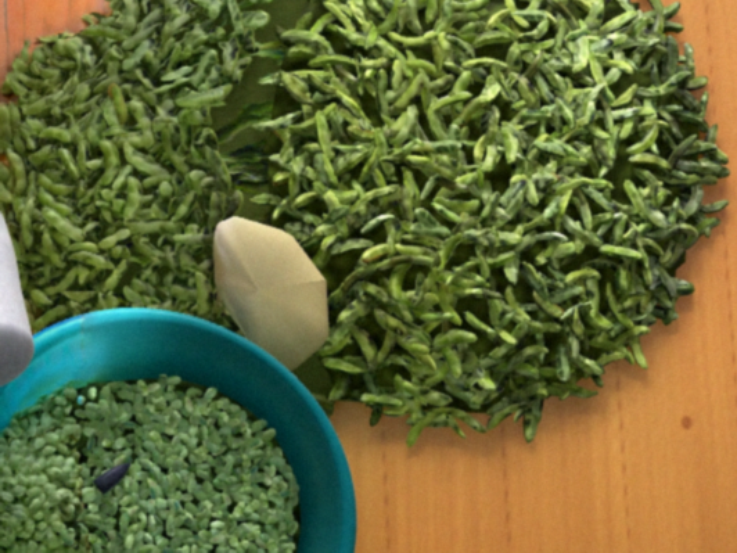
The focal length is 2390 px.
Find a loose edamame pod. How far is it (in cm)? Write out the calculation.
Location: (130, 198)
Edge pixels: (131, 220), (136, 178)
Apparent span = √((136 - 131)² + (220 - 178)²) = 42 px
Physical span ≈ 4.3 cm
Distance = focal length × physical span / apparent span = 2390 × 4.3 / 42 = 244.7 cm
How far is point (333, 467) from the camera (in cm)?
238.9
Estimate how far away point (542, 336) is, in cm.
251.8
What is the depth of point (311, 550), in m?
2.447
